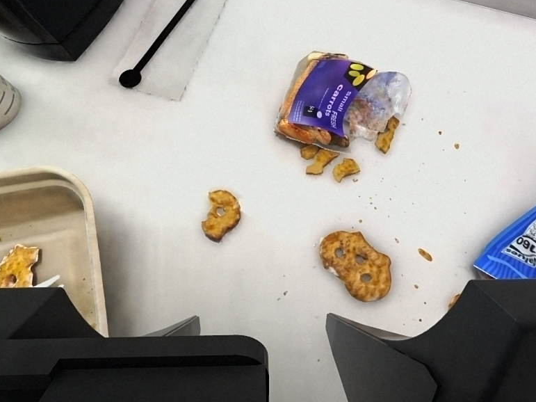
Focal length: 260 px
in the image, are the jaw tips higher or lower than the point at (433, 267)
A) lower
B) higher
A)

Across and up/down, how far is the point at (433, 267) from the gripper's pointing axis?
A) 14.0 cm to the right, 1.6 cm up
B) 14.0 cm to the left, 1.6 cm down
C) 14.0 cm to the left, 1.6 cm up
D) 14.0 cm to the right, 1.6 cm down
D)

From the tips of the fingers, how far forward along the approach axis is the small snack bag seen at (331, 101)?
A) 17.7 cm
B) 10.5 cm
B)

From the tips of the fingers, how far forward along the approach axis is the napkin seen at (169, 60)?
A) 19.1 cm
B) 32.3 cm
A)

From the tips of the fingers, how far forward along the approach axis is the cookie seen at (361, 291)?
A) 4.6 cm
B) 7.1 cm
A)

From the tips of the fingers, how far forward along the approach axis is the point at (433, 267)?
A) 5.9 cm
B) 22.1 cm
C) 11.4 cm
A)

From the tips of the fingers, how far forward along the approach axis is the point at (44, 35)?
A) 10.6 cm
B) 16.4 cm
B)

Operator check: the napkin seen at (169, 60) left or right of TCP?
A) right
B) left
B)

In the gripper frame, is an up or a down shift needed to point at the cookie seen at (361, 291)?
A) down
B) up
A)

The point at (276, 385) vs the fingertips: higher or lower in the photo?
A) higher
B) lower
B)

